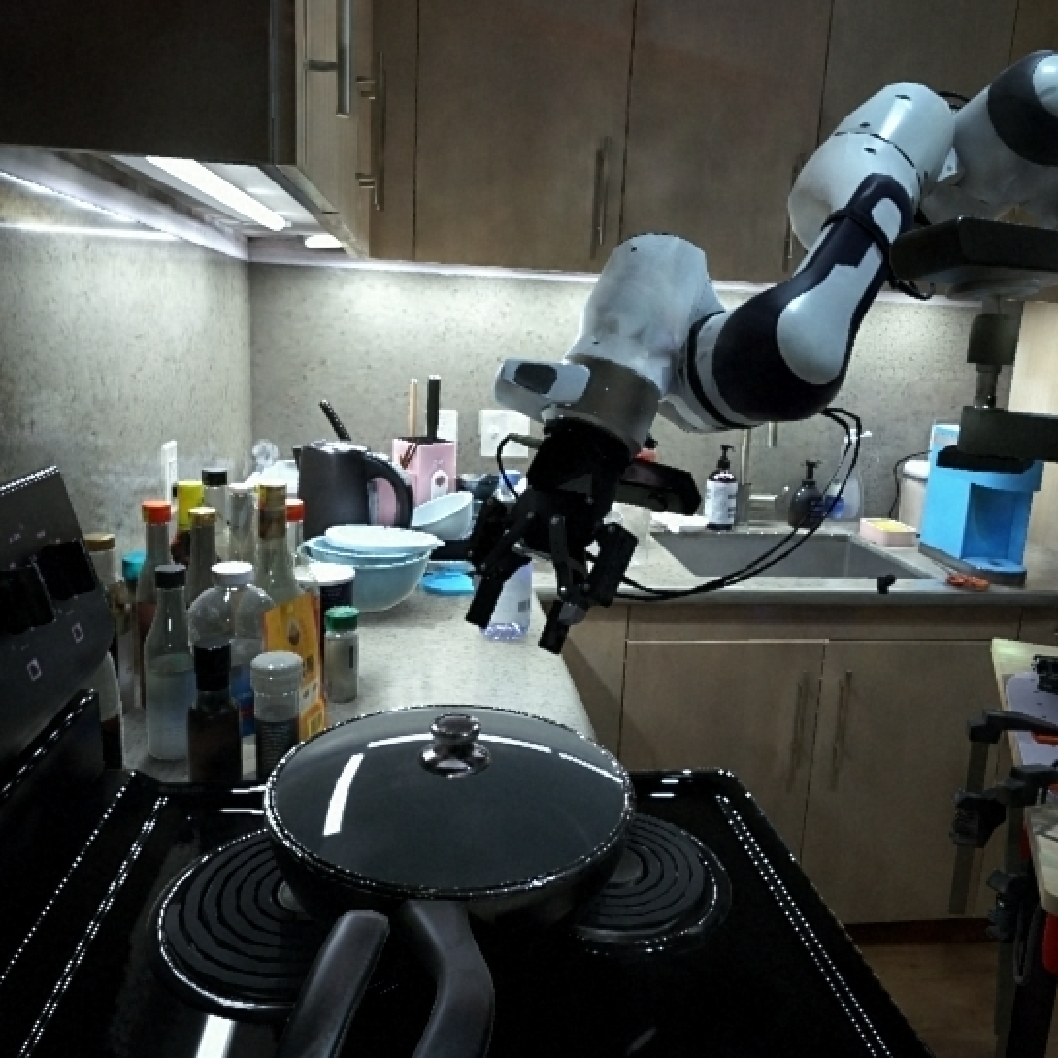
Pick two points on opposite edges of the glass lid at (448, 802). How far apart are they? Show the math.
Actual size ≈ 26.4 cm
Edge pixels: (264, 802), (634, 802)
Apparent size = 634 - 264 = 370 px
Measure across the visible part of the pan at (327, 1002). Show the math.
Actual size ≈ 2.8 cm
Edge pixels: (306, 979), (360, 1001)
Apparent size = √((360 - 306)² + (1001 - 979)²) = 58 px
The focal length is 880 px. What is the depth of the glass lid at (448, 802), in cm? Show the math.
Distance = focal length × actual size / apparent size = 880 × 26.4 / 370 = 62.8 cm
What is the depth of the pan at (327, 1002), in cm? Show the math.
Distance = focal length × actual size / apparent size = 880 × 2.8 / 58 = 42.5 cm
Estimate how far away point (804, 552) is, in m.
2.204
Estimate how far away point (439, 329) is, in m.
2.103
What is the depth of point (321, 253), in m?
2.027
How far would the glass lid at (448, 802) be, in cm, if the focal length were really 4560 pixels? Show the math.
Distance = focal length × actual size / apparent size = 4560 × 26.4 / 370 = 325.4 cm
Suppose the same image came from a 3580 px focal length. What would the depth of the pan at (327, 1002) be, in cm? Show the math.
Distance = focal length × actual size / apparent size = 3580 × 2.8 / 58 = 172.8 cm
